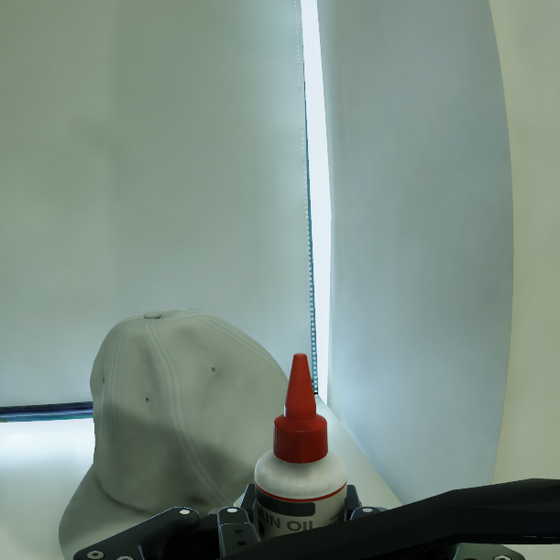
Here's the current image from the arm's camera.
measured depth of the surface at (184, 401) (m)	0.26
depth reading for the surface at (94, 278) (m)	0.56
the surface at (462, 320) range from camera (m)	0.26
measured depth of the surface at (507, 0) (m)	0.19
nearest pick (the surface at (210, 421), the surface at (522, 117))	surface at (522, 117)
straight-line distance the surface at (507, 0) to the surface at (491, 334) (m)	0.22
